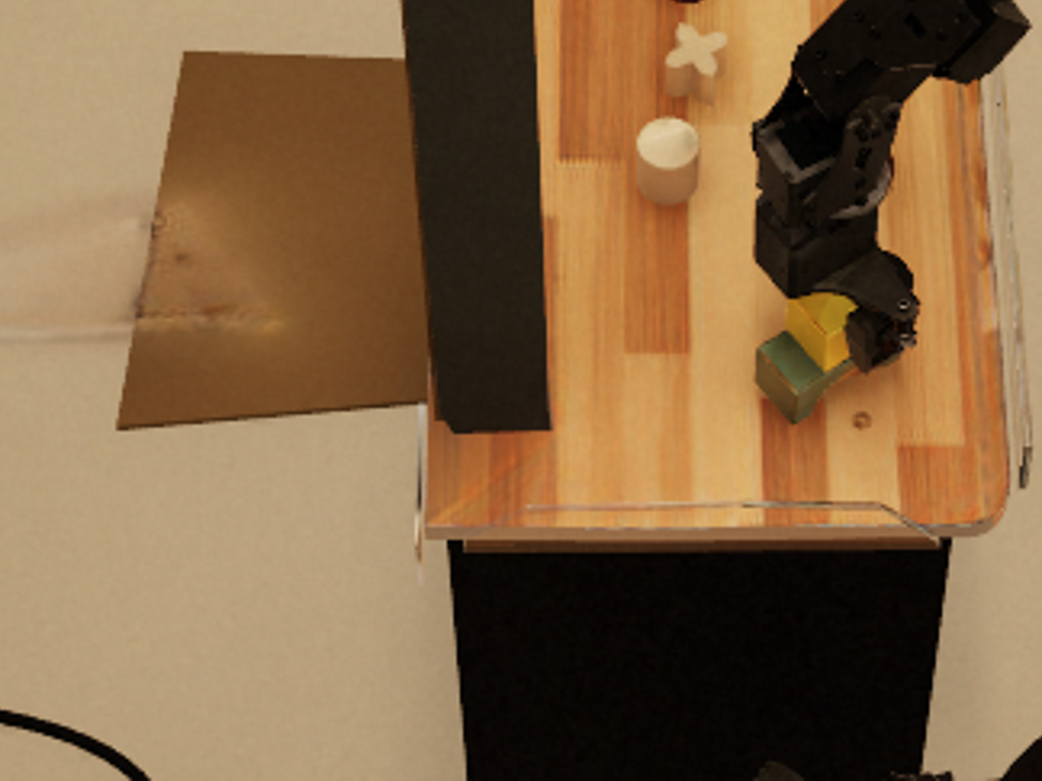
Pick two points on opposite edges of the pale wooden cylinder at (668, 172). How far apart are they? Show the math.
Physical size ≈ 4.0 cm
Edge pixels: (668, 118), (668, 205)
Size in pixels = 205 - 118 = 87 px
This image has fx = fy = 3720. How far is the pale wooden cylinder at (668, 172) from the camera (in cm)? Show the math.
Distance = focal length * physical size / size in pixels = 3720 * 4.0 / 87 = 171.0 cm
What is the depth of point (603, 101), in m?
1.738
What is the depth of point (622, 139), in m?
1.726
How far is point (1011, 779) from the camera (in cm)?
156.1
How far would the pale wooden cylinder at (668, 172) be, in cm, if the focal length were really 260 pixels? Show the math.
Distance = focal length * physical size / size in pixels = 260 * 4.0 / 87 = 12.0 cm
